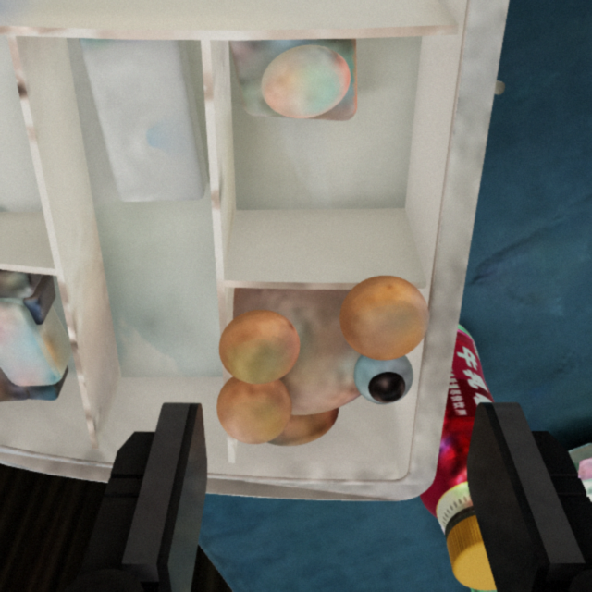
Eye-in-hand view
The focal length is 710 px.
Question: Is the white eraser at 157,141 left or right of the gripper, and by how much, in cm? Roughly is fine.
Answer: Left by 4cm.

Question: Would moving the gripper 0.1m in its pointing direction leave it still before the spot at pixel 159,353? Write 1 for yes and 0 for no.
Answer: 0

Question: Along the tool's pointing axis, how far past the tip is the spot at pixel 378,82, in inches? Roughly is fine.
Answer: 3in.

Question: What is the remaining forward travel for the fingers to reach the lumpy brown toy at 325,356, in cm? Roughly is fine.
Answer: 4cm.

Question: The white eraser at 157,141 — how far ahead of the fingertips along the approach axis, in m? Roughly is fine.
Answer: 0.07m.

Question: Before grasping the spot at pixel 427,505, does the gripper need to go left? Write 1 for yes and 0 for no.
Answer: 0

